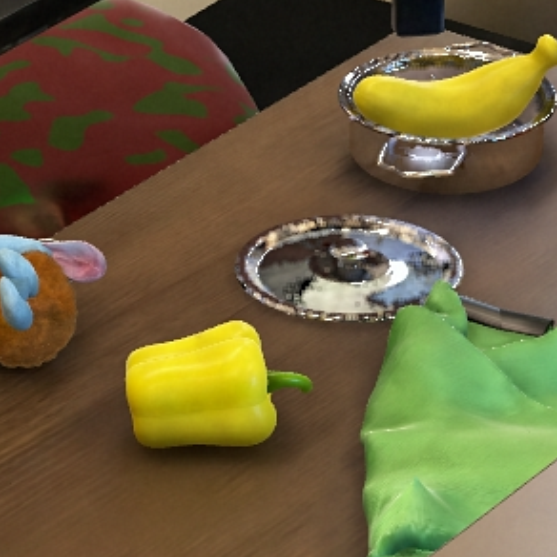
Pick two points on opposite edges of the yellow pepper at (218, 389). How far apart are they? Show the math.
True size: about 6.3 cm
Edge pixels: (131, 415), (279, 372)
Apparent size = sqrt((279 - 131)^2 + (415 - 372)^2) = 154 px
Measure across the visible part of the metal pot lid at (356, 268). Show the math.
True size: about 9.9 cm
Edge pixels: (235, 268), (463, 268)
Apparent size = 463 - 235 = 228 px
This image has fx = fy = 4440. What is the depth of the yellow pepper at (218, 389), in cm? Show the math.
Depth = focal length * true size / apparent size = 4440 * 6.3 / 154 = 181.6 cm
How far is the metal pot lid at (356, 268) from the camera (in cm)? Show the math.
Depth = focal length * true size / apparent size = 4440 * 9.9 / 228 = 192.8 cm
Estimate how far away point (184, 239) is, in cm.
194.8
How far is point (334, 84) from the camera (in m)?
2.095
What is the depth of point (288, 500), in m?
1.750
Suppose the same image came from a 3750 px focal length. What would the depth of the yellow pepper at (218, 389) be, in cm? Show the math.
Depth = focal length * true size / apparent size = 3750 * 6.3 / 154 = 153.4 cm
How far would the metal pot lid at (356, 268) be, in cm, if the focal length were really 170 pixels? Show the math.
Depth = focal length * true size / apparent size = 170 * 9.9 / 228 = 7.4 cm
